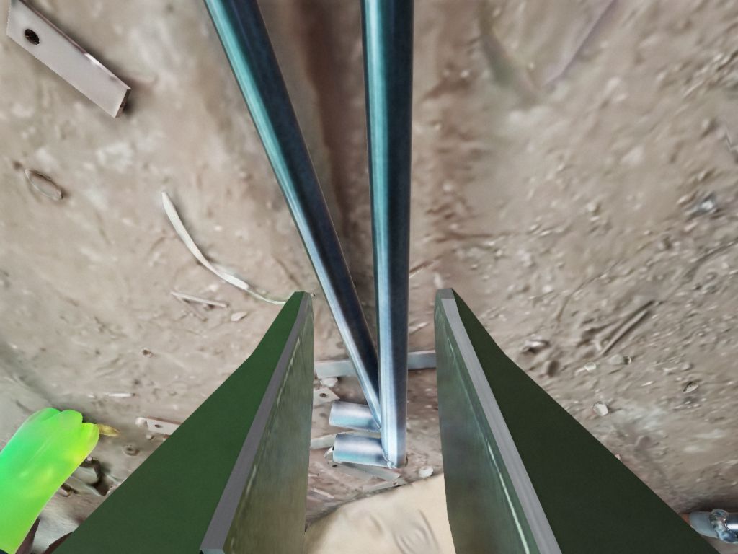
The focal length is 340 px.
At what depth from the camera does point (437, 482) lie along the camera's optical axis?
0.329 metres

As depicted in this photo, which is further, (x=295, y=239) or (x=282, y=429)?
(x=295, y=239)

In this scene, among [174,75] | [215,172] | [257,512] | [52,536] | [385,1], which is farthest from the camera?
[52,536]

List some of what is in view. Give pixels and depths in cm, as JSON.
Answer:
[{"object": "whitish curved strip", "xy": [231, 279], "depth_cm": 21.4}, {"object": "drilled plate", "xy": [103, 80], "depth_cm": 15.4}]

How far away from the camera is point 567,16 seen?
0.131 m

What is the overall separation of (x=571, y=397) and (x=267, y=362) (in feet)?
0.871

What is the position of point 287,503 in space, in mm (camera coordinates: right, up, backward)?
(-17, -48, -71)

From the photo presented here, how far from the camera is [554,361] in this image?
23.9 centimetres

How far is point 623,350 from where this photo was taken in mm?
227

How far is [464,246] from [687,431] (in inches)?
10.12

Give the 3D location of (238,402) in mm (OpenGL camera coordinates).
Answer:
(-24, -23, -63)

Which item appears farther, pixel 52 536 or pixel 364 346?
pixel 52 536

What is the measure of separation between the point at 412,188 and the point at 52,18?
17.4 centimetres

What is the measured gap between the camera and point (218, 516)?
46mm

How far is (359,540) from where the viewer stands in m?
0.336

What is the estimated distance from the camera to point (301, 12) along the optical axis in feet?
0.443

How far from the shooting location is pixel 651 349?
0.738 ft

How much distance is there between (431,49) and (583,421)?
0.955 ft
